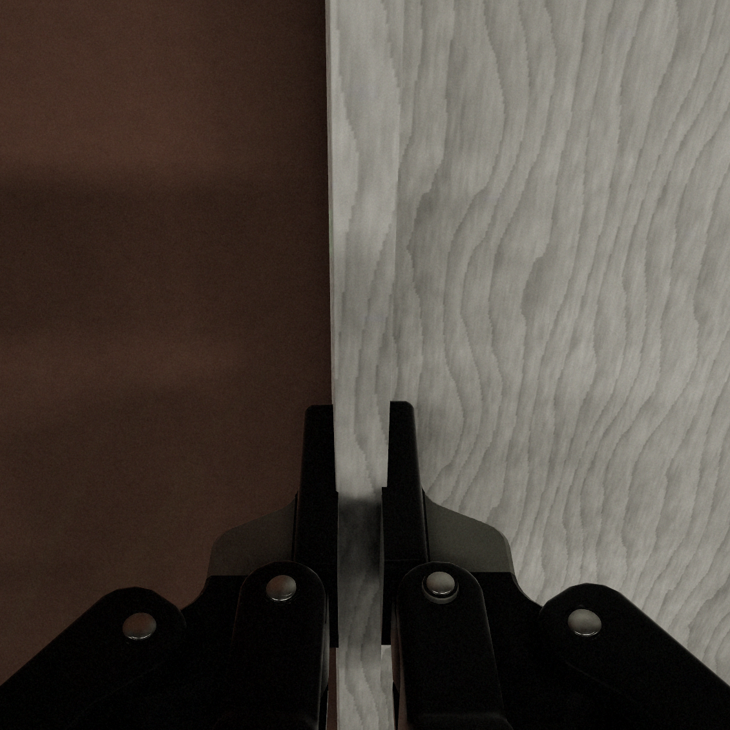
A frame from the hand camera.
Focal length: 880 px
**Length of the straight line joining the point at (154, 110) and the point at (424, 435)? Give it in cm. Reply in plain English.**
Taking depth into account, the point at (154, 110) and the point at (424, 435) are 8.3 cm apart.

**What's the range from the camera to the point at (340, 472)? Give it in cm. Reply in plain English.**
As far as I can tell, the point at (340, 472) is 13.5 cm from the camera.

**Distance from camera: which is greater, the point at (72, 526) or the point at (362, 191)? Reply in plain English.**
Comparing how far the point at (72, 526) and the point at (362, 191) are from the camera, the farther is the point at (72, 526).

